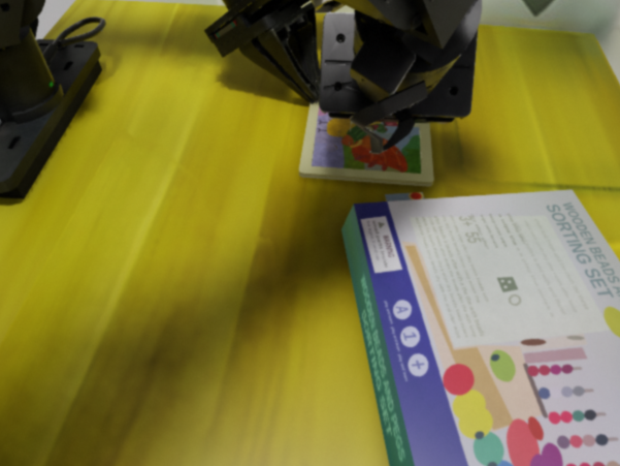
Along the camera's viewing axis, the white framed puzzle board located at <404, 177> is 39.6 cm out.
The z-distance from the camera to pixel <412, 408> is 25.2 cm.
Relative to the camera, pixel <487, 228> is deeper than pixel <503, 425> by 8.4 cm.
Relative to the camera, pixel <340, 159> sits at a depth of 40.9 cm.
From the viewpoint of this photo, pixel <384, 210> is 34.2 cm away.
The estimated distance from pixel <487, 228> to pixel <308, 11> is 25.1 cm.
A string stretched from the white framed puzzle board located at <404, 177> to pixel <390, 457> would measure 21.3 cm.
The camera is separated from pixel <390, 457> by 25.9 cm.
